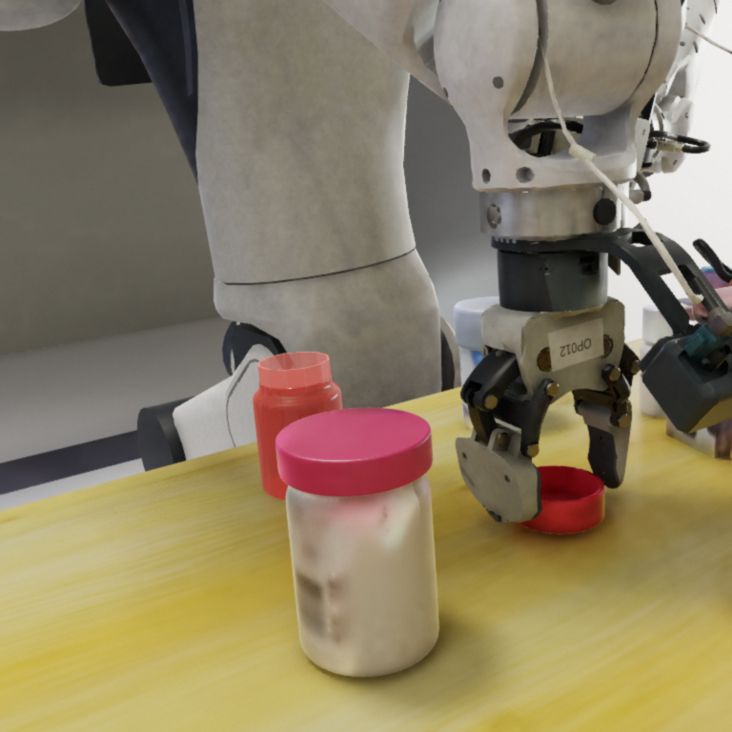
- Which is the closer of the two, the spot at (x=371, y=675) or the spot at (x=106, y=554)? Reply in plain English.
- Going with the spot at (x=371, y=675).
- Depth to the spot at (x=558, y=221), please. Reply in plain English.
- About 14.4 in from the camera.
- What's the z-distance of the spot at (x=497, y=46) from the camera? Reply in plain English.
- The camera is 13.3 in from the spot at (x=497, y=46).
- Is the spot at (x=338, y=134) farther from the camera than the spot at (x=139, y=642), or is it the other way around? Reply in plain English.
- The farther one is the spot at (x=338, y=134).
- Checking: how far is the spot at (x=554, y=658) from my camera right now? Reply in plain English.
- Roughly 12.6 in from the viewpoint.
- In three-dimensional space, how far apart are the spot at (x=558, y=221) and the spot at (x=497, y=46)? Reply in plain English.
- Looks like 3.3 in.
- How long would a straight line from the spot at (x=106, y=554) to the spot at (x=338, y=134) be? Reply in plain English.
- Just about 17.8 in.
